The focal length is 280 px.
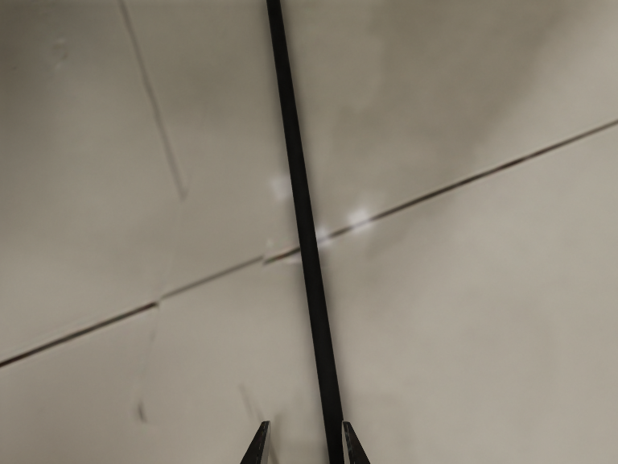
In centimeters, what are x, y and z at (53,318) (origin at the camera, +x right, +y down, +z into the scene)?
(-15.0, 5.1, 16.4)

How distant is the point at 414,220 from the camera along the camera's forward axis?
0.18 m

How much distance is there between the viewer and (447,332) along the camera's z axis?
0.534ft

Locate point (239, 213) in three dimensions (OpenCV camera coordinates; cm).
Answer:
(-4.5, -1.2, 17.9)

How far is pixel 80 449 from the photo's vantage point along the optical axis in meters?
0.15

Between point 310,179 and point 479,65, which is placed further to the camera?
point 479,65

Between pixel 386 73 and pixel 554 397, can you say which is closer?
pixel 554 397

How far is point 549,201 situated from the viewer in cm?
18.2

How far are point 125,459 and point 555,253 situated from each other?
0.899ft

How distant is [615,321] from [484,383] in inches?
3.51

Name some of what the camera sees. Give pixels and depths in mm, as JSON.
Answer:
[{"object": "black rod", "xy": [321, 349], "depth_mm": 152}]

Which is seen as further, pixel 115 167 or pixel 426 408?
pixel 115 167

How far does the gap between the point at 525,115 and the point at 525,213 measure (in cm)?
7.3

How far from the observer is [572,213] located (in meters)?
0.18

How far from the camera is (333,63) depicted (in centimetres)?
20.6

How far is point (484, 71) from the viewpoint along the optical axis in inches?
8.06

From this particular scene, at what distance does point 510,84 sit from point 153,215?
26.5cm

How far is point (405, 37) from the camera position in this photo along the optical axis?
8.33 inches
